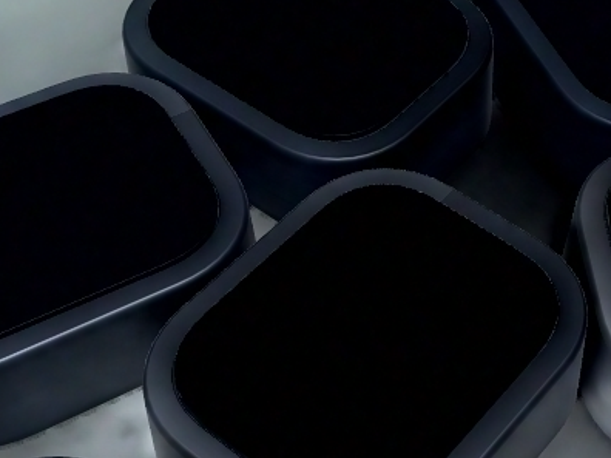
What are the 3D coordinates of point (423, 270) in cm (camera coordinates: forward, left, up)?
(18.4, -1.8, -0.6)

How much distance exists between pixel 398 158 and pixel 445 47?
0.079 ft

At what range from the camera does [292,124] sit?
204 millimetres

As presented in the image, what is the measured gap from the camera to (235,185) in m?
0.198

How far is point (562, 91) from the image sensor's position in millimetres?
208

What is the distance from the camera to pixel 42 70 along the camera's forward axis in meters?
0.247

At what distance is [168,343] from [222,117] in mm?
46

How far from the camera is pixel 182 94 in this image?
0.214 meters

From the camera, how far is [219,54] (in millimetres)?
216

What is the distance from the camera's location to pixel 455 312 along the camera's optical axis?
179 millimetres

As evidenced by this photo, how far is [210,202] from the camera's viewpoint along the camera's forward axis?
0.638ft

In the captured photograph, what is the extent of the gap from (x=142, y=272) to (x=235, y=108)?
0.121 ft

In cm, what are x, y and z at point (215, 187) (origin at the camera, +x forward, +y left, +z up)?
(19.8, 1.4, 0.7)

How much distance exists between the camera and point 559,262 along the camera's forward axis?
0.606 feet

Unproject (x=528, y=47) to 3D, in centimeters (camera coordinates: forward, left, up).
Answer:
(21.6, -3.9, 3.2)
